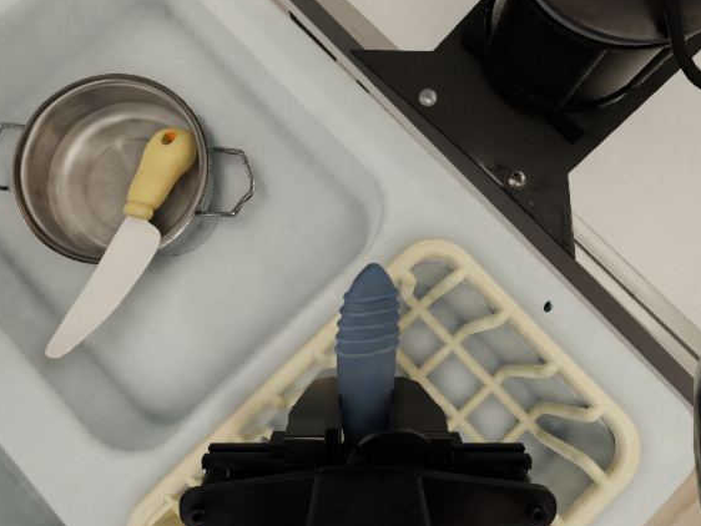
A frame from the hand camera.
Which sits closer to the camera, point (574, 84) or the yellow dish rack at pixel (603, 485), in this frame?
The yellow dish rack at pixel (603, 485)
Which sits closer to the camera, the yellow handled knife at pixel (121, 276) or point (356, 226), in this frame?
The yellow handled knife at pixel (121, 276)
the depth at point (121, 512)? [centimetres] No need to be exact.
22 cm
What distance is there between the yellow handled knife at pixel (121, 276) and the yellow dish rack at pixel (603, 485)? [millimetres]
233 mm
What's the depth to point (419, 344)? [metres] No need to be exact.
0.27 m
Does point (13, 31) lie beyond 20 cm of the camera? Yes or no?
Yes
